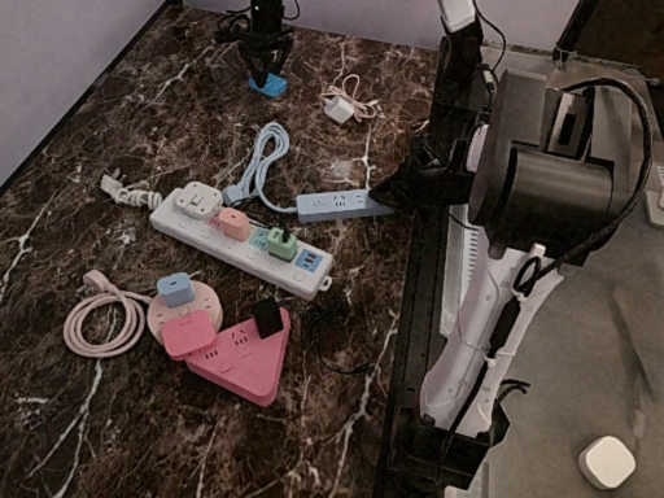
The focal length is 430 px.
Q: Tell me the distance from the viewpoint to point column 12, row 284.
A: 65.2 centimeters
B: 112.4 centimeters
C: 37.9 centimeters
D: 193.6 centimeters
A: A
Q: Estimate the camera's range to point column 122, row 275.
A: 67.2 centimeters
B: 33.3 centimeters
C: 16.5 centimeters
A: A
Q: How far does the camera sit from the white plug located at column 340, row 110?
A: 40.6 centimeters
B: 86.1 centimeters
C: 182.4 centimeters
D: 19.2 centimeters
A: B
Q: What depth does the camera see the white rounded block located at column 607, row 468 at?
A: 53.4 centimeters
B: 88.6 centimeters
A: A
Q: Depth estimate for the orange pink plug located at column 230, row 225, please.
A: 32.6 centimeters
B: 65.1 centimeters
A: B
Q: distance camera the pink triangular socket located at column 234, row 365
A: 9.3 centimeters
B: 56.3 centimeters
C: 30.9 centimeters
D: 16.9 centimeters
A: B
